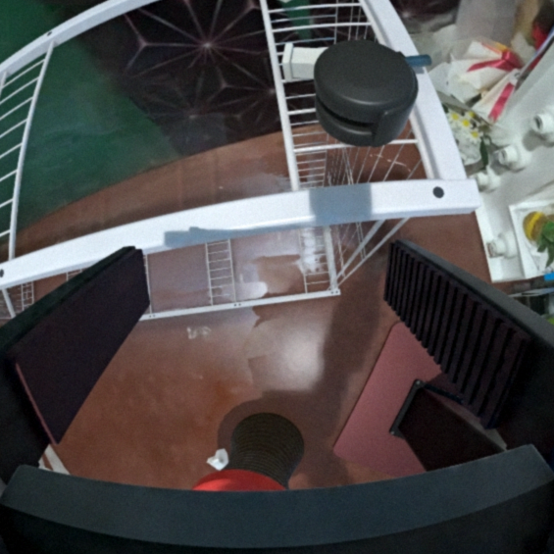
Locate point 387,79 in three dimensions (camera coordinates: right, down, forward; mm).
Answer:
(51, -92, 127)

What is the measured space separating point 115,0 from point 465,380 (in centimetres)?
39.2

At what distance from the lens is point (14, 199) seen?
0.659 feet

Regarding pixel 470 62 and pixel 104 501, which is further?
pixel 470 62

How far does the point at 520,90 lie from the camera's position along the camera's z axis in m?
0.53

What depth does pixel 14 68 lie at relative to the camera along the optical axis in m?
0.24

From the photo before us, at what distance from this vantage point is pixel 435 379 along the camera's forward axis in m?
0.90

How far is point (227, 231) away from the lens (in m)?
0.17

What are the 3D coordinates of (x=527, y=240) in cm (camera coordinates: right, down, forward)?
(70.0, -11.8, 72.7)

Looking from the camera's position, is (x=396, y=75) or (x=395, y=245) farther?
(x=396, y=75)

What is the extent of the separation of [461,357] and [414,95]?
0.416ft

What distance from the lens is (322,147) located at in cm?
17.4

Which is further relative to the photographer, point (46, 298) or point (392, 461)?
point (392, 461)

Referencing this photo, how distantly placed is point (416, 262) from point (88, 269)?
0.09 metres

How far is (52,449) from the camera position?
103.9cm

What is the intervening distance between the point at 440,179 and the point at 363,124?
50 millimetres

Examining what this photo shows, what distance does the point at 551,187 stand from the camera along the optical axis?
0.55 m
